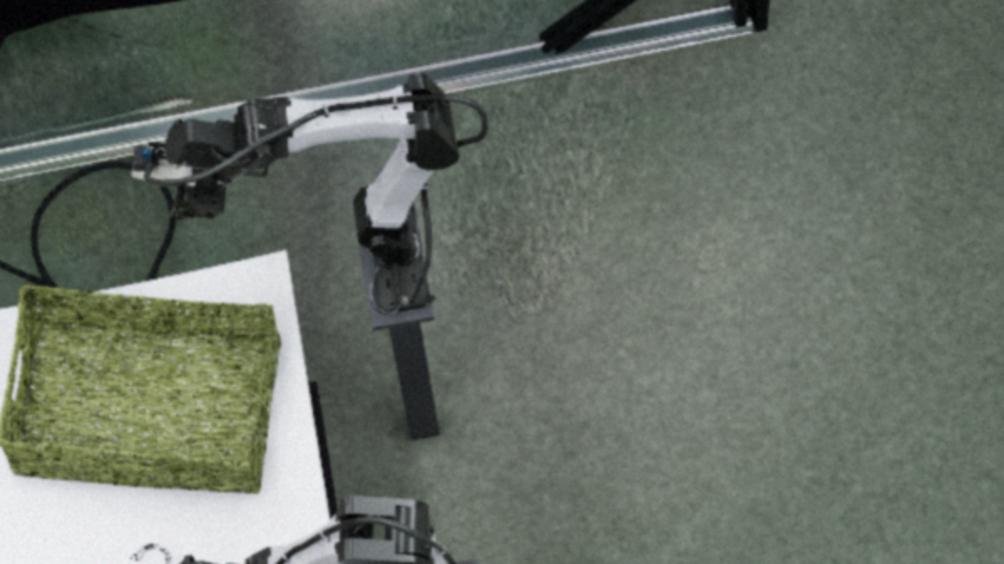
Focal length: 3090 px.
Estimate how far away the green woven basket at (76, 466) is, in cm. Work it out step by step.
Actual span ≈ 39.6 cm
Edges: (6, 380), (272, 401)
Span in the image = √((272 − 6)² + (401 − 380)²) = 267 px
Distance from the camera = focal length × actual span / span in the image = 3090 × 39.6 / 267 = 458.3 cm
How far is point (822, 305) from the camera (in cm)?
536.0
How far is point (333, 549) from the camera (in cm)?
414.1
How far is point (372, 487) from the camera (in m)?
5.308
